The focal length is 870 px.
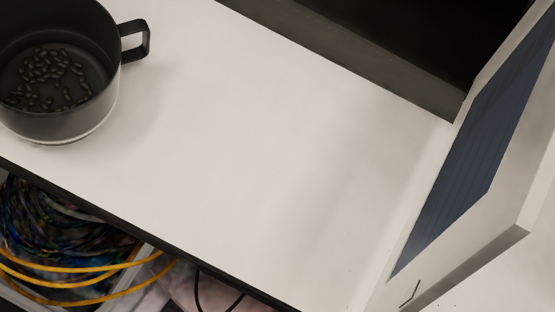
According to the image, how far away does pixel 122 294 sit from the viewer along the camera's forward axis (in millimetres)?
956

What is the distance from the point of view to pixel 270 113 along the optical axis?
84.5 cm

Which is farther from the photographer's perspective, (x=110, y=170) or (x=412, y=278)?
(x=110, y=170)

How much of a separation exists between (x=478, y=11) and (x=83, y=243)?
549 mm

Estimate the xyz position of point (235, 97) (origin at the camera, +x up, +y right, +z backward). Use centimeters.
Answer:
(5.7, -4.1, -84.6)

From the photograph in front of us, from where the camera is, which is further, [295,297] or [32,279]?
[32,279]

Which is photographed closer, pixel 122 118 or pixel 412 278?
pixel 412 278

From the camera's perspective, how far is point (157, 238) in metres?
0.779

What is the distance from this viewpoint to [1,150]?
2.586 ft

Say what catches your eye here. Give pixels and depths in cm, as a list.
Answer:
- black cup (104, 60): 82.3 cm

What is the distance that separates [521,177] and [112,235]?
77.2cm

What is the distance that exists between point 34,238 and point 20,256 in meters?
0.034

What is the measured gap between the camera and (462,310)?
79.7 centimetres

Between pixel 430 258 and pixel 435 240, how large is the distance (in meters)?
0.019

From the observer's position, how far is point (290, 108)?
2.790ft

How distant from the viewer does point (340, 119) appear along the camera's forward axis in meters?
0.854

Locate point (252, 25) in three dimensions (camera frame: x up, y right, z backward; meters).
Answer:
(0.132, -0.025, -0.881)

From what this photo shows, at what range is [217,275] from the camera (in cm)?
79.2
